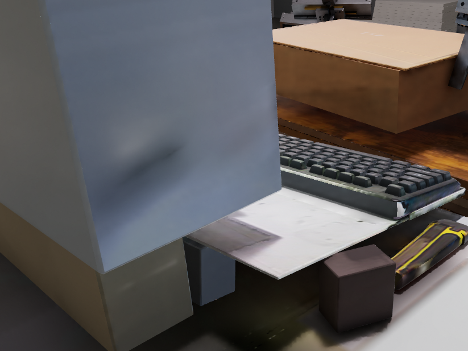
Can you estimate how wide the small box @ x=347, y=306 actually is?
about 0.063 meters
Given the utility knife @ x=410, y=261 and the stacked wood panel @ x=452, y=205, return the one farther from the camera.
the stacked wood panel
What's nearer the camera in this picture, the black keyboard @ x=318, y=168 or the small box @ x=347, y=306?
the small box
